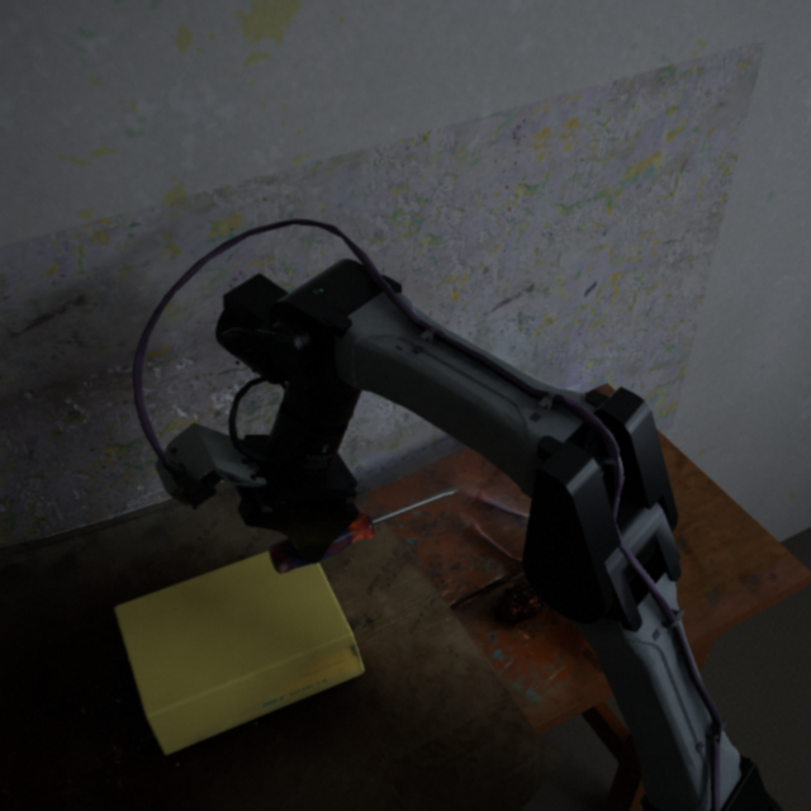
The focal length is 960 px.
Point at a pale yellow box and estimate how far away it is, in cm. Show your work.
Pixel: (276, 636)
Endpoints: (135, 682), (336, 600)
Apparent size = √((336 - 135)² + (682 - 600)²) = 217 px
Actual size ≈ 19.4 cm
Distance = focal length × actual size / apparent size = 960 × 19.4 / 217 = 85.8 cm
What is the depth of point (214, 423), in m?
1.01
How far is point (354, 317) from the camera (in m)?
0.66
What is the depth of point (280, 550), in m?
0.85
